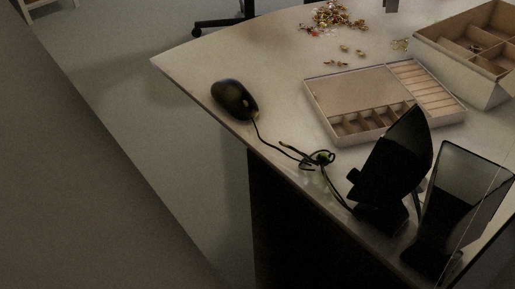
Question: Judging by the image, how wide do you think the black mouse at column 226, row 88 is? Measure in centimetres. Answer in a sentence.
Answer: A grasp on the black mouse at column 226, row 88 requires a jaw opening of about 5.4 centimeters.

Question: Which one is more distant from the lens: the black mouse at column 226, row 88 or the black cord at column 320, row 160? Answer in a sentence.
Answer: Of the black mouse at column 226, row 88 and the black cord at column 320, row 160, the camera is farther from the black mouse.

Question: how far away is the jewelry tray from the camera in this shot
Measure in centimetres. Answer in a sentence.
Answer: The camera sees the jewelry tray at a depth of 63.0 centimeters.

